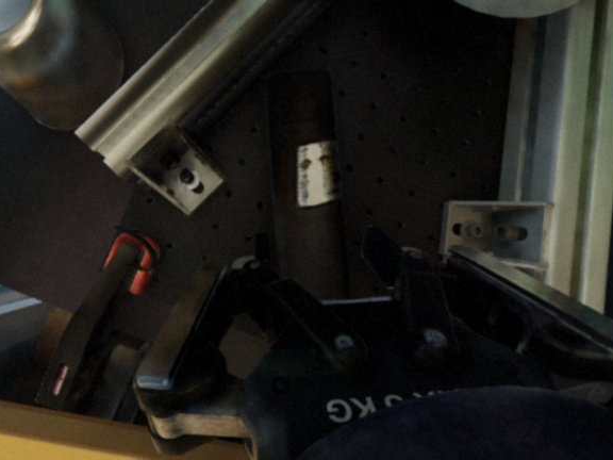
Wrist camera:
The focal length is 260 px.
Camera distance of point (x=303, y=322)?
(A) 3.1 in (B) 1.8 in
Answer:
(A)
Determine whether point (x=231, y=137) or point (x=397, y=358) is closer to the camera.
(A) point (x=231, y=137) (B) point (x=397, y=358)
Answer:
(B)
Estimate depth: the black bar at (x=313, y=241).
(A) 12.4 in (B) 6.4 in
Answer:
(B)
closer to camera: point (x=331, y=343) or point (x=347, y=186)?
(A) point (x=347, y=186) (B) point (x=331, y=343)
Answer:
(B)
